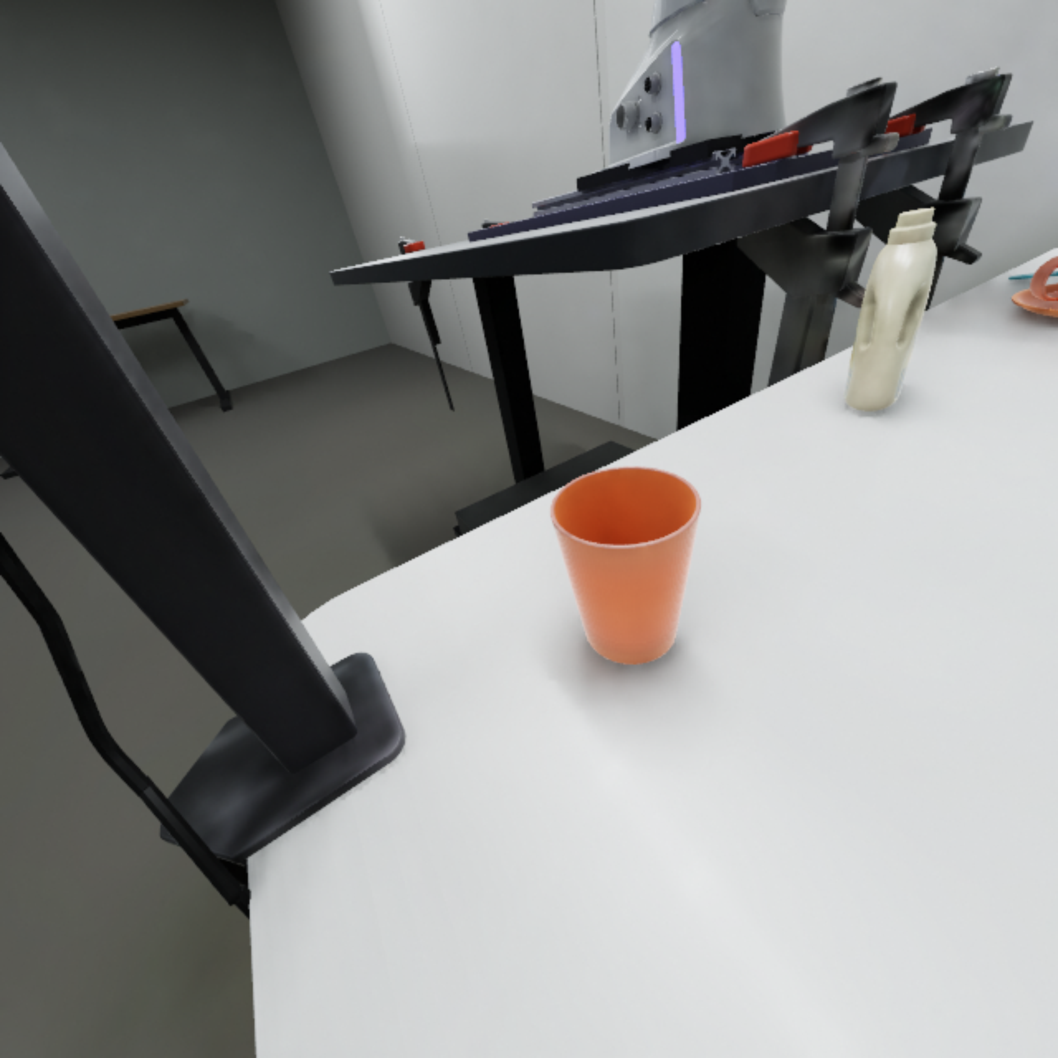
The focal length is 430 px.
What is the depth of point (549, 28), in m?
1.316
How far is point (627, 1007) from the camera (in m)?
0.082
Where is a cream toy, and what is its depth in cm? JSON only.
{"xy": [893, 341], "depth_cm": 22.4}
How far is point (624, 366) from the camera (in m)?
1.680
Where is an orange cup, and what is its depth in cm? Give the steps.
Location: (600, 524)
Opposite edges: (598, 652), (633, 466)
Apparent span = √((633 − 598)² + (652 − 466)²) = 189 px
True span ≈ 6.1 cm
Depth = focal length × true span / apparent span = 430 × 6.1 / 189 = 13.9 cm
